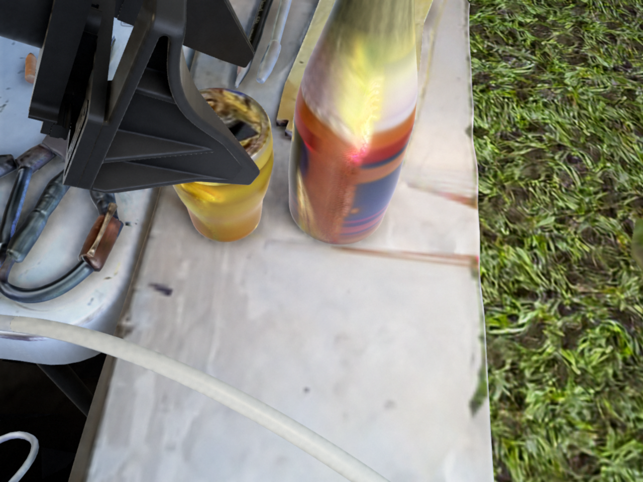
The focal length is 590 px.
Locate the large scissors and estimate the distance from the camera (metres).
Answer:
(53, 192), 0.370 metres

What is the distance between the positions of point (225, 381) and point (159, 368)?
0.178m

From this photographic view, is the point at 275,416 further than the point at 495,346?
No

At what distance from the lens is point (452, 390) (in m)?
0.328

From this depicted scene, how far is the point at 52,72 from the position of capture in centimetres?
21.5

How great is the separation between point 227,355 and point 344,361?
2.57 inches

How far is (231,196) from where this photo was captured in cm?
31.1

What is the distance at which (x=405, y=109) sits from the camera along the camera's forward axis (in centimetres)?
28.5

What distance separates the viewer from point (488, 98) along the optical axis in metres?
1.547

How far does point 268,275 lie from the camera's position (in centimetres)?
35.5

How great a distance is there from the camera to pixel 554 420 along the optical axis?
1.098 metres

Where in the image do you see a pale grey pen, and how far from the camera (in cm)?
(283, 9), 47.5 cm

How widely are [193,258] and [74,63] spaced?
0.152 m

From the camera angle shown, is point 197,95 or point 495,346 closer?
point 197,95

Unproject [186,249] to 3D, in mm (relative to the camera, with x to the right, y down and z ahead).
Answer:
(-83, 5, 360)

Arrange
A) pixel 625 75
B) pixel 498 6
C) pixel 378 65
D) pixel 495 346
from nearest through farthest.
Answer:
pixel 378 65 < pixel 495 346 < pixel 625 75 < pixel 498 6

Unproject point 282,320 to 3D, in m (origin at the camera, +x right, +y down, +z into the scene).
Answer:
(-0.023, 0.046, 0.340)

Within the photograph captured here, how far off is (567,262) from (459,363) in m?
1.060

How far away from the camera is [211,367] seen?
1.057 ft
